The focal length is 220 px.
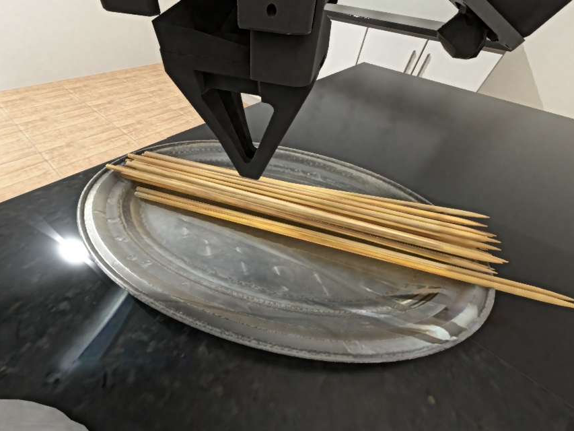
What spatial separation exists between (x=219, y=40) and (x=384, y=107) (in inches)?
16.86

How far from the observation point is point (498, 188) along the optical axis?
296mm

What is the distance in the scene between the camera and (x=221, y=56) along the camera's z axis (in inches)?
3.35

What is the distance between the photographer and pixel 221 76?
98mm

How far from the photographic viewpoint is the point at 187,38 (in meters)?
0.083

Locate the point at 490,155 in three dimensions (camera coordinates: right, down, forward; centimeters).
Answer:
(28.9, -8.6, 35.1)

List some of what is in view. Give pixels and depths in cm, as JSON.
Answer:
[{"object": "bamboo skewer", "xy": [291, 215], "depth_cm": 17.9}]

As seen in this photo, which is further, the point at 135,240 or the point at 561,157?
the point at 561,157

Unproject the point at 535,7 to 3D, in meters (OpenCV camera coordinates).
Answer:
(0.074, -0.063, 0.074)

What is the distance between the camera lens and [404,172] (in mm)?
292

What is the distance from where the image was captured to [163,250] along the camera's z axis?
16.4 cm

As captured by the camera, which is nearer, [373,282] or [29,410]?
[29,410]

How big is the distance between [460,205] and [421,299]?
152 millimetres

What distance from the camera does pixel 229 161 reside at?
0.783 feet

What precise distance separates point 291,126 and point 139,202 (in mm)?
236

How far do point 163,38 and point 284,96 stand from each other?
0.054m

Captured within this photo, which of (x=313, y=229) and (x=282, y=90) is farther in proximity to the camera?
(x=313, y=229)

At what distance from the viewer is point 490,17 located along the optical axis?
0.077 metres
